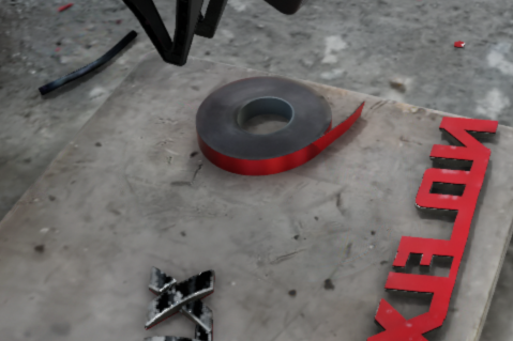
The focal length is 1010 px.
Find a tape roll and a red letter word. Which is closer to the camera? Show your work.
Tape roll: at (310, 104), depth ≈ 67.4 cm
Red letter word: at (396, 331), depth ≈ 54.1 cm
Compare the depths: 54.1 < 67.4
Closer to the camera: red letter word
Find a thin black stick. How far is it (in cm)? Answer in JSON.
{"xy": [127, 39], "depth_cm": 81.2}
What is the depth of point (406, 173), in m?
0.65
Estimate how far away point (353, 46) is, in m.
0.82
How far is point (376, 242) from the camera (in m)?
0.60
